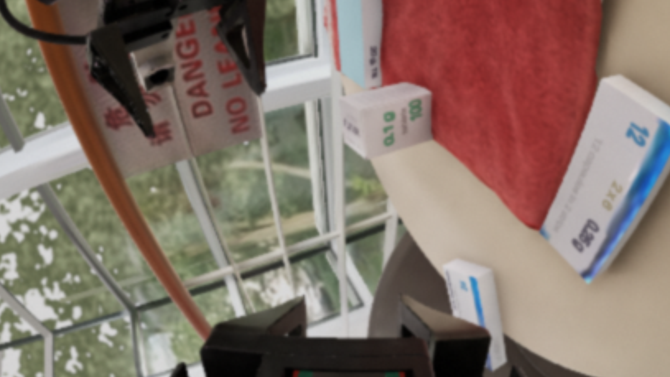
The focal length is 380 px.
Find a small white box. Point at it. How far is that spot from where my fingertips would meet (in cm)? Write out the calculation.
Where the fingertips would meet: pixel (351, 307), depth: about 18.4 cm
Small white box: pixel (381, 124), depth: about 28.7 cm
Forward = object depth - fingertip depth = 28.7 - 18.4 = 10.3 cm
Right of the fingertips: about 2.2 cm
Down from the fingertips: about -10.8 cm
Distance = sqrt(forward^2 + right^2 + down^2) = sqrt(10.3^2 + 2.2^2 + (-10.8)^2) = 15.1 cm
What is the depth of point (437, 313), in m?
0.14
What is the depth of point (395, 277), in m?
0.94
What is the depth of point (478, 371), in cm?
10.9
